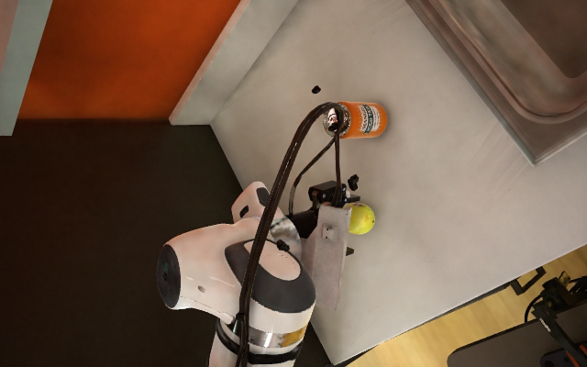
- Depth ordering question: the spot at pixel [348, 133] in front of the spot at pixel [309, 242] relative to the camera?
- no
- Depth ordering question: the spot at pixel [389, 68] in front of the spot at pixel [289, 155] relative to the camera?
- no
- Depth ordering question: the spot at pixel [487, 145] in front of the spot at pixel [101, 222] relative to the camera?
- yes
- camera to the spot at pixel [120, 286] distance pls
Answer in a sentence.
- It's 722mm away.
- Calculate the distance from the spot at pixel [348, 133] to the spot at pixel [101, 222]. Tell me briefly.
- Roughly 444mm in a straight line.
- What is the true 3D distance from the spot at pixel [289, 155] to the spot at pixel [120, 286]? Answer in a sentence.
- That's roughly 458mm.
